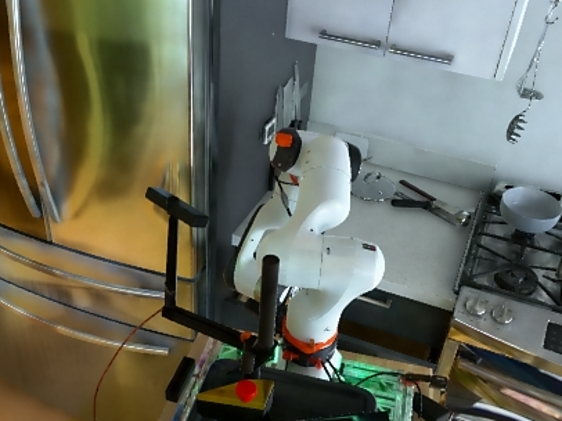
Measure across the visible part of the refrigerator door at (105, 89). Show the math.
True span ~ 46.5 cm
Edge pixels: (16, 89), (207, 89)
Span in pixels = 207 - 16 = 191 px
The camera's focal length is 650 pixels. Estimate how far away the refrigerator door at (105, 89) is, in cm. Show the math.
Distance = focal length * true span / span in pixels = 650 * 46.5 / 191 = 158.2 cm
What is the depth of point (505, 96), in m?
2.070
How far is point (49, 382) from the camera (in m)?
2.396
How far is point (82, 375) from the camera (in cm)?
227.5
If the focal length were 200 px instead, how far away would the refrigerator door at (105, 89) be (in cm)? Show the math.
Distance = focal length * true span / span in pixels = 200 * 46.5 / 191 = 48.7 cm
